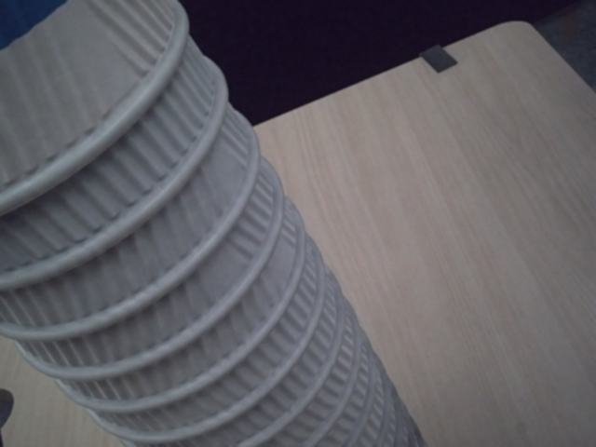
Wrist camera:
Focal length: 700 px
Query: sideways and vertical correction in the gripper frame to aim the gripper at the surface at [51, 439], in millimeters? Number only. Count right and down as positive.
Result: (-173, 243)
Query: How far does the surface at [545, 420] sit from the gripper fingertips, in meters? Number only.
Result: 0.296
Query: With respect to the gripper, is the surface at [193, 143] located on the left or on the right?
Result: left
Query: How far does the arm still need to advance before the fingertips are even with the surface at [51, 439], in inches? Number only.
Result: 12.6
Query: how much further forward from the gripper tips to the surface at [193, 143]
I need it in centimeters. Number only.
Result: 5.3
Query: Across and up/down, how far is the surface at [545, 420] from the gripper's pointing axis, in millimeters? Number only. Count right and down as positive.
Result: (125, 156)
